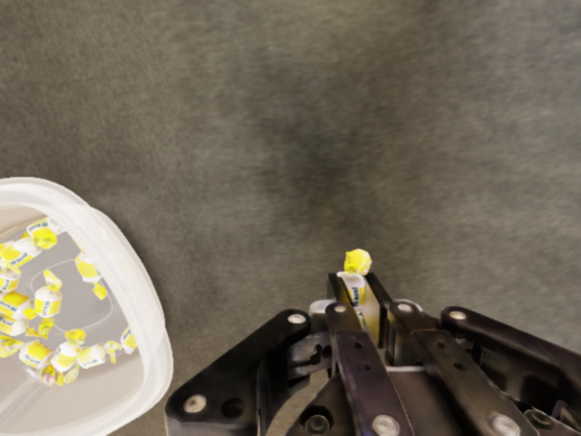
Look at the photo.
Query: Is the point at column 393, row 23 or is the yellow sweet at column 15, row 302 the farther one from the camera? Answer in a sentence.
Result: The more distant is the yellow sweet at column 15, row 302.
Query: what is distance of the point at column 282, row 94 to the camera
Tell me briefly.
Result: Somewhere near 20.6 cm.
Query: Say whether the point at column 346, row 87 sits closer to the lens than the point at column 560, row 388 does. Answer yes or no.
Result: No.
